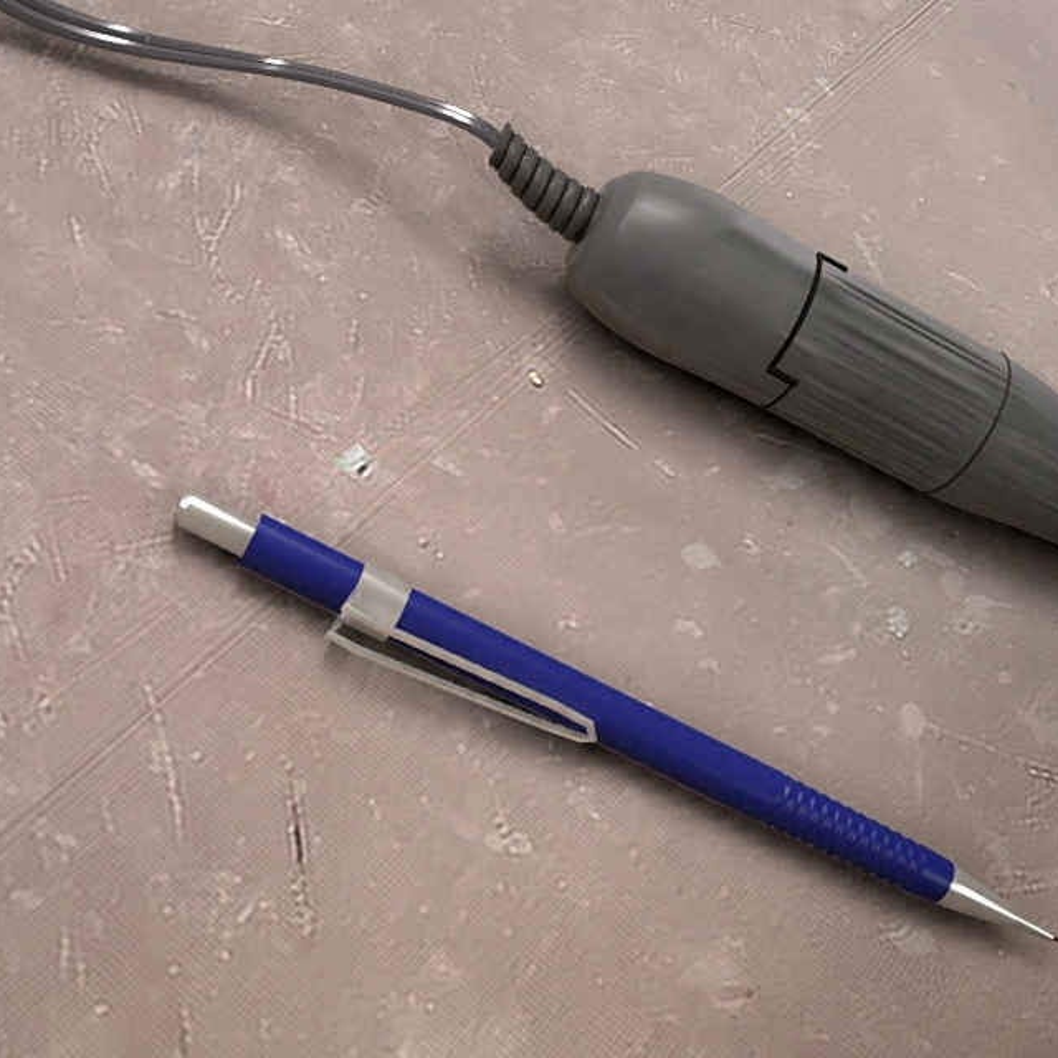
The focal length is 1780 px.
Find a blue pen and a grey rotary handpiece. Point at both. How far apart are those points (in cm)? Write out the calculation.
Blue pen: at (387, 600), depth ≈ 27.2 cm
Grey rotary handpiece: at (972, 420), depth ≈ 31.3 cm
Gap across the image ≈ 10.5 cm
Depth gap = 31.3 - 27.2 = 4.1 cm
Straight-line distance = √(gap across the image² + depth gap²) = √(10.5² + 4.1²) = 11.3 cm
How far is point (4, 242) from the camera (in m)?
0.287
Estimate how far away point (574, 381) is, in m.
0.317
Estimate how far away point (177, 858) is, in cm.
25.2
